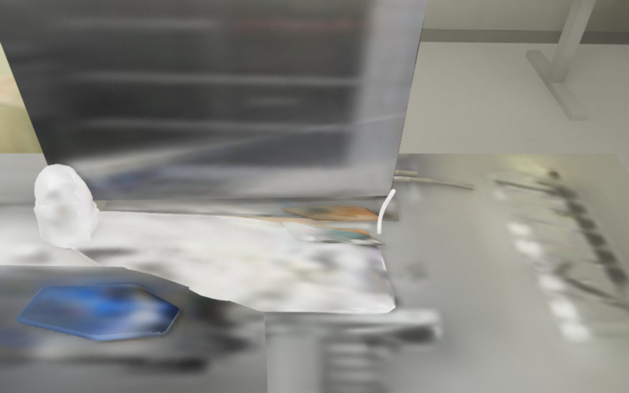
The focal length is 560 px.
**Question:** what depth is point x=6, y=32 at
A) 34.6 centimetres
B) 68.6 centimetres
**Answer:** B

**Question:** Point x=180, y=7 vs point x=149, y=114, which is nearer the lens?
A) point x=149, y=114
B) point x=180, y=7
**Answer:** B

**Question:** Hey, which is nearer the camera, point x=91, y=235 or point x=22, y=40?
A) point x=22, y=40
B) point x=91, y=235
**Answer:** A

